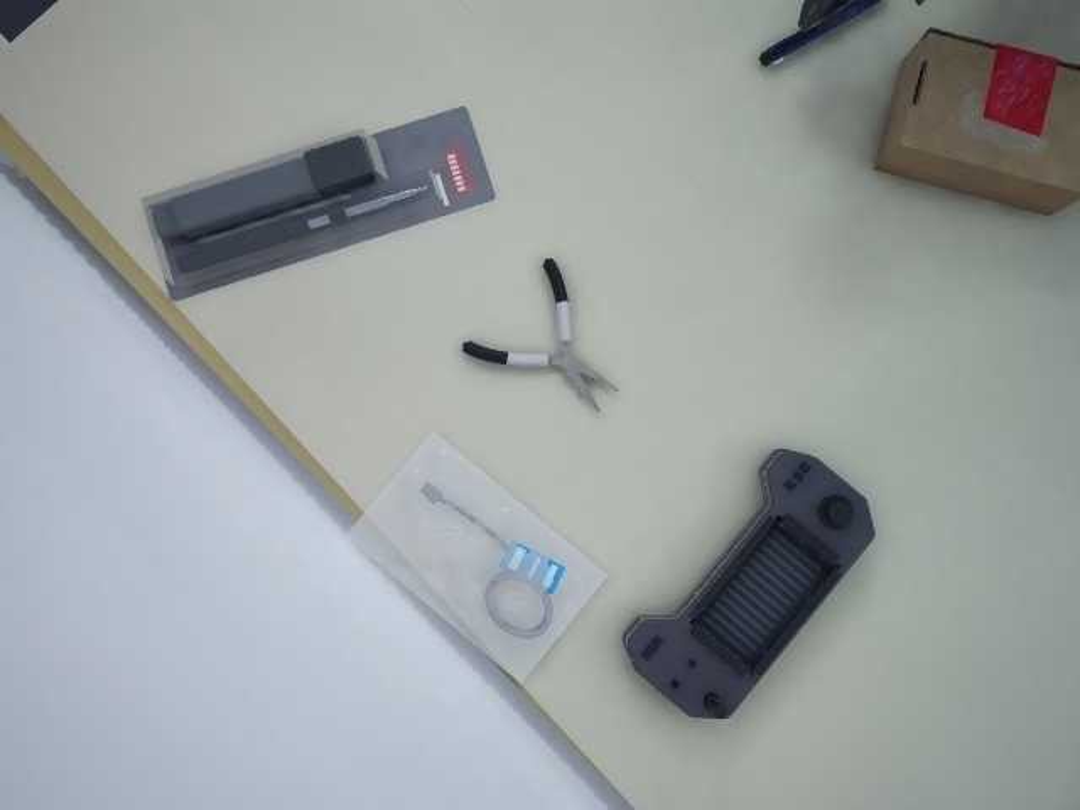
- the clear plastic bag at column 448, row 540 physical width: 11 cm
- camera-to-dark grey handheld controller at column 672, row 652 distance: 68 cm
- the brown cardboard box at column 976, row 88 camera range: 69 cm
